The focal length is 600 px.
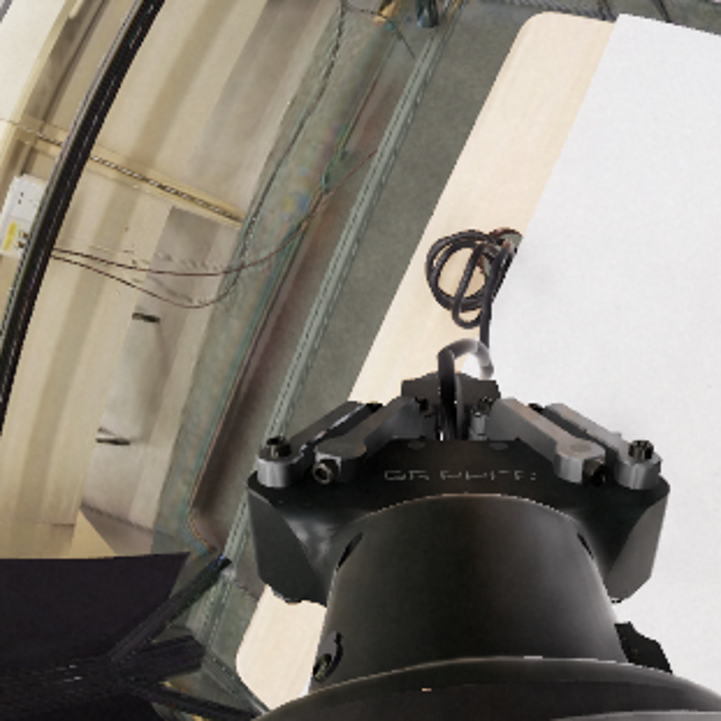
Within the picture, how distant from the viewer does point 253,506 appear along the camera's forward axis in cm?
12.2

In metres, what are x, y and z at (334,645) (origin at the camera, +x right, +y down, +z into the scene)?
(-0.004, 0.037, 0.071)

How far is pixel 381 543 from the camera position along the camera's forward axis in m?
0.089

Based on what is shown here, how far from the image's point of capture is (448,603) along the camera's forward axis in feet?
0.224

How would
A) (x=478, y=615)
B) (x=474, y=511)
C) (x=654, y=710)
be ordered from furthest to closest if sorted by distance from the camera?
(x=474, y=511), (x=478, y=615), (x=654, y=710)

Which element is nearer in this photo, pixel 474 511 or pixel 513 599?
pixel 513 599

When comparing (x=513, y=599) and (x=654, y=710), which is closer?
(x=654, y=710)

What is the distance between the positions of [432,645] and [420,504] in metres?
0.034

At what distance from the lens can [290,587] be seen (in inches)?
4.69

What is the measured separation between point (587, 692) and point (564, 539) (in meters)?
0.049

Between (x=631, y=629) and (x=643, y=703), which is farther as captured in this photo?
(x=631, y=629)

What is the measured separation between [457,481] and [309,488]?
0.103 ft

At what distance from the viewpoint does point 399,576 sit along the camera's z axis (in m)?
0.078

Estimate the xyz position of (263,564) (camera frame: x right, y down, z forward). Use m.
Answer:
(-0.022, 0.045, 0.125)

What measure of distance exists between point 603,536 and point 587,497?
0.011 m

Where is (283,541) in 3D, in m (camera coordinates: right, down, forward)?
(-0.016, 0.036, 0.116)

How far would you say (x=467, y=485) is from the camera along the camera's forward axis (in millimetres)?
122

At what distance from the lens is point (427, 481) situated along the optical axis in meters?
0.125

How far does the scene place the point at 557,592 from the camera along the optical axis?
7.1 cm

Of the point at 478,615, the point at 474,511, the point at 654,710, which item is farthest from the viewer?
the point at 474,511

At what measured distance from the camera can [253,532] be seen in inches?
4.93

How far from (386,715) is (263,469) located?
3.27 inches

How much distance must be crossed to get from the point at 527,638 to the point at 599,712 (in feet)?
0.077
